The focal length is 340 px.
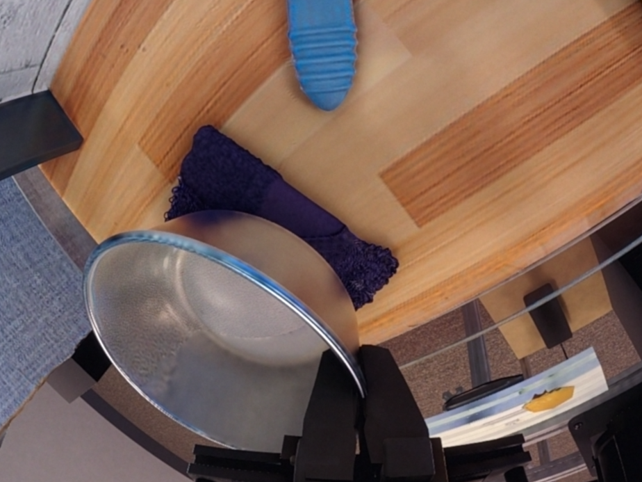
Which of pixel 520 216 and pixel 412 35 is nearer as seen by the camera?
pixel 412 35

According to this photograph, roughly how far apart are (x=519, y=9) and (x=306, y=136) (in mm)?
98

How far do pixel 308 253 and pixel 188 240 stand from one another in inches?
1.67

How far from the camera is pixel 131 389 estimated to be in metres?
1.500

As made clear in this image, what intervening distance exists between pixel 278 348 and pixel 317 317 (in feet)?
0.277

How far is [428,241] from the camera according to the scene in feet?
0.476

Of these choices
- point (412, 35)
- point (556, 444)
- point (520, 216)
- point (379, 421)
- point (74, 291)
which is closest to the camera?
point (379, 421)

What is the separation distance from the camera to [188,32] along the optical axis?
0.397ft

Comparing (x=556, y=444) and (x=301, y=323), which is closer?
(x=301, y=323)

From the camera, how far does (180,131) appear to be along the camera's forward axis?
14.6 cm

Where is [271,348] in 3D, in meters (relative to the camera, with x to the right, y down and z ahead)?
(-0.024, 0.053, 0.162)

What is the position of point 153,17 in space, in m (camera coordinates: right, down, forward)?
(-0.077, -0.100, 0.120)

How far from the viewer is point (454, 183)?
13.0cm

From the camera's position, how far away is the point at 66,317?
18.7 centimetres

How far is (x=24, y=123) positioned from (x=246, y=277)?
0.165 m

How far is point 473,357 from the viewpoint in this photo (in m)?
0.359

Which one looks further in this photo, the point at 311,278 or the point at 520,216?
the point at 520,216

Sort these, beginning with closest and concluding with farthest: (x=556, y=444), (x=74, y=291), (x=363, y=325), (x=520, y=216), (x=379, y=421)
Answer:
1. (x=379, y=421)
2. (x=520, y=216)
3. (x=363, y=325)
4. (x=74, y=291)
5. (x=556, y=444)

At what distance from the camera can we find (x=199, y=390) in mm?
156

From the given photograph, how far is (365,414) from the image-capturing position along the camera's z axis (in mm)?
88

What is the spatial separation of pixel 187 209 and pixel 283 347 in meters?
0.080

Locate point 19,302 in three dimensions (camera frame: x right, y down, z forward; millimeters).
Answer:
(-200, 42, 164)

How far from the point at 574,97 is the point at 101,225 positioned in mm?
259
